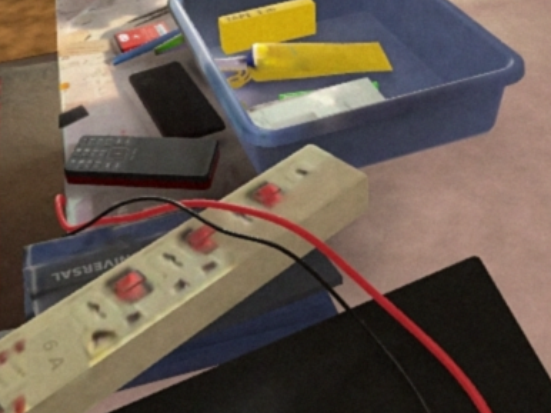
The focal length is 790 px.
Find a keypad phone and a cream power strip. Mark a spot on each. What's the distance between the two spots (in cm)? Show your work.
Keypad phone: at (162, 153), depth ≈ 59.6 cm
Cream power strip: at (153, 296), depth ≈ 41.5 cm
Gap across the image ≈ 6.8 cm
Depth gap = 59.6 − 41.5 = 18.1 cm
Total distance = √(gap across the image² + depth gap²) = √(6.8² + 18.1²) = 19.3 cm
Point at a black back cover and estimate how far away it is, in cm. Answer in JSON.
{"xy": [191, 116], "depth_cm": 64.2}
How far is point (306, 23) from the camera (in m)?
0.723
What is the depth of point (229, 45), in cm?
71.6
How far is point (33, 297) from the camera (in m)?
0.466
